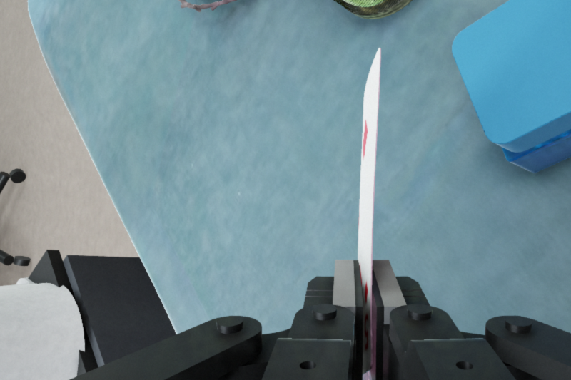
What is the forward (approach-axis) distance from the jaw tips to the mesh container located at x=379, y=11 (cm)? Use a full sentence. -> Looking down the gripper's axis, the fingertips are behind the mesh container located at x=379, y=11 by 23.2 cm.
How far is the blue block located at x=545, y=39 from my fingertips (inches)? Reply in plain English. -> Straight-line range from the fingertips to the blue block located at x=545, y=39: 5.9 in.
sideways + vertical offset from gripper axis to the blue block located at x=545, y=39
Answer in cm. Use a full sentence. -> Aligning the claw with the blue block located at x=545, y=39 in the gripper's own frame takes 8.2 cm to the right and 7.8 cm up.
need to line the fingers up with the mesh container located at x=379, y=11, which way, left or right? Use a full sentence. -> The mesh container located at x=379, y=11 is positioned to the gripper's right.
